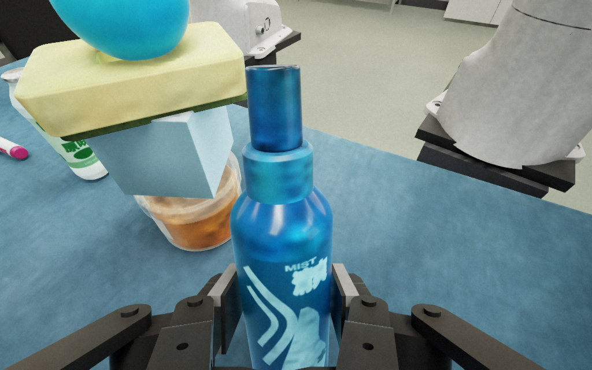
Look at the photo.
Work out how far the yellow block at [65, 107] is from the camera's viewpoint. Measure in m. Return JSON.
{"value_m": 0.126}

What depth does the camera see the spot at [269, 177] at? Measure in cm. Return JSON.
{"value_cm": 8.4}

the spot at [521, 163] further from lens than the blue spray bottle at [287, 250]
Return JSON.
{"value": true}

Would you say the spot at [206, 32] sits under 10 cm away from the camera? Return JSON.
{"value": false}

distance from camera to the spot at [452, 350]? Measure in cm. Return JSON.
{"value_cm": 6.8}

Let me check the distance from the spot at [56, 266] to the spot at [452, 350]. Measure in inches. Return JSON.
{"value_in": 11.9}

